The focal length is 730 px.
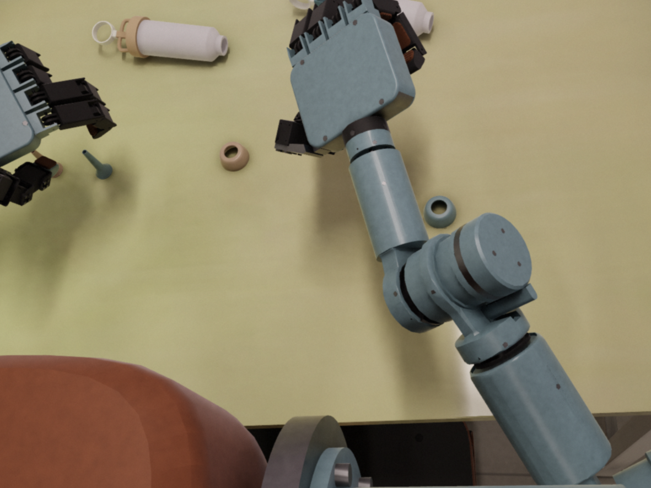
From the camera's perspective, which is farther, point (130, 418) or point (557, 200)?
point (557, 200)

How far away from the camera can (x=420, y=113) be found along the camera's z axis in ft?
2.956

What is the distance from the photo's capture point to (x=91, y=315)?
885 millimetres

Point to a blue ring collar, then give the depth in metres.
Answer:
(436,223), 0.829 metres

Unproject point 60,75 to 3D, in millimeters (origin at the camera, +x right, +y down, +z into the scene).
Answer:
(-376, -240, 1046)

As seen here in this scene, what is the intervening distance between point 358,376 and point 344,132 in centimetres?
28.0

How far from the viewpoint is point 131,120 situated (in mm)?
988

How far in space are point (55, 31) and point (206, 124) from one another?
1.018ft

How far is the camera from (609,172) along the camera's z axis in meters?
0.821

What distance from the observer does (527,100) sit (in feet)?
2.881

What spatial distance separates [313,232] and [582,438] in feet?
1.355

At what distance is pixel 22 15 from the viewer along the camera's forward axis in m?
1.109

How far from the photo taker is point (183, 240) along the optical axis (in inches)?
35.42

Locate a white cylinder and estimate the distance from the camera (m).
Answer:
[197,39], 0.962 m

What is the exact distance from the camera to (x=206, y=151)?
94.4 cm

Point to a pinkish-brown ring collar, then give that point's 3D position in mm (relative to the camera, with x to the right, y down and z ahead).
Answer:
(242, 160), at (-103, -105, 914)

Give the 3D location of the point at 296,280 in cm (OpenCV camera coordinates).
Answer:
(-3.4, 4.2, 84.8)

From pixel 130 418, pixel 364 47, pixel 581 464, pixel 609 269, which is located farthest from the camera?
pixel 609 269

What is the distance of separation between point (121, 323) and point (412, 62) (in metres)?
0.456

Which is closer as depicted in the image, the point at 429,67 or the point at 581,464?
the point at 581,464
